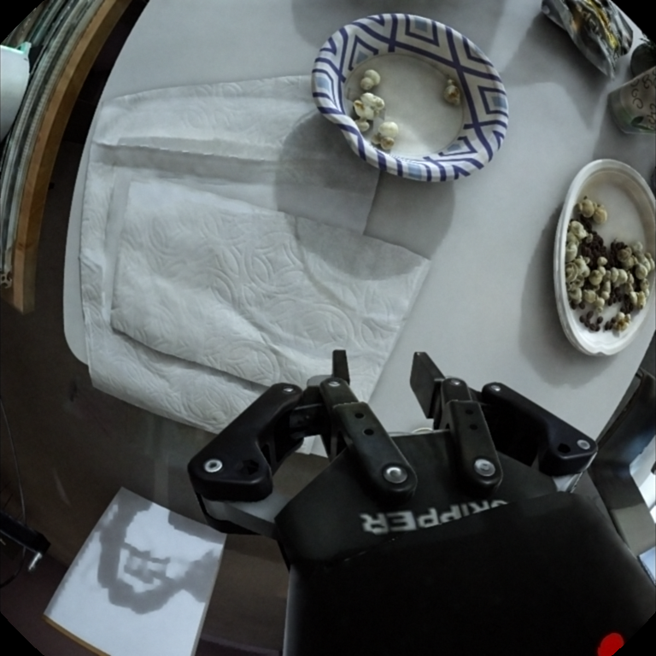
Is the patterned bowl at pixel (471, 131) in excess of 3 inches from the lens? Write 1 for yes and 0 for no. 1
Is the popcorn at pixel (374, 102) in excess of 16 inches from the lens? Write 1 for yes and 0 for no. 0
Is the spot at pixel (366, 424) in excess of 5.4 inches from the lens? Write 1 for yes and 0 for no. 0
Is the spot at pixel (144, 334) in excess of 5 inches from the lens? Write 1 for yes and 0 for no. 1
